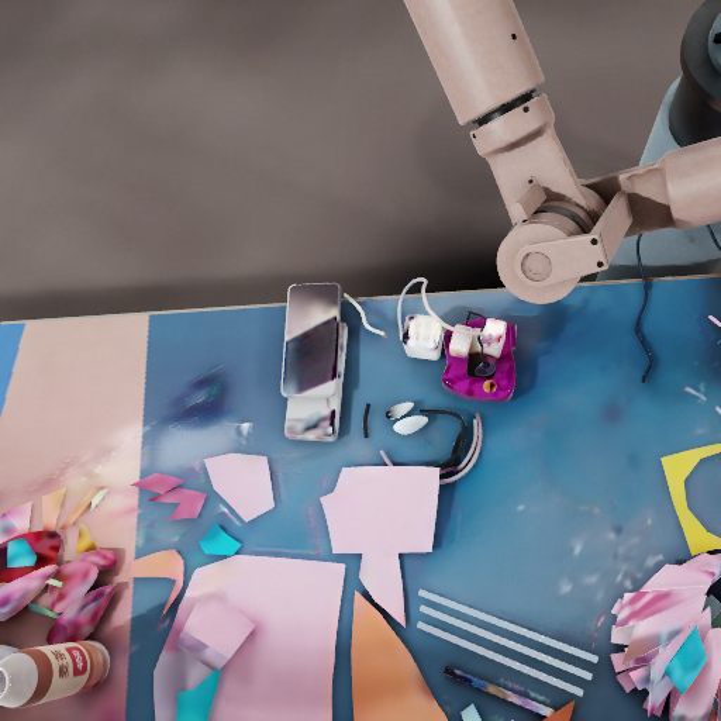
Looking at the phone near (309, 325) and point (692, 538), the camera sits closer to point (692, 538).
Measured point to point, the phone near (309, 325) and the pink decoration near (88, 618) are 45.9 cm apart.
Relative to point (518, 159), the pink decoration near (88, 618) is further back by 28.1 cm.
The range from the camera to point (247, 514) is 85.6 cm.
From the viewpoint of this photo, the drink bottle near (75, 665) is 75.7 cm away.
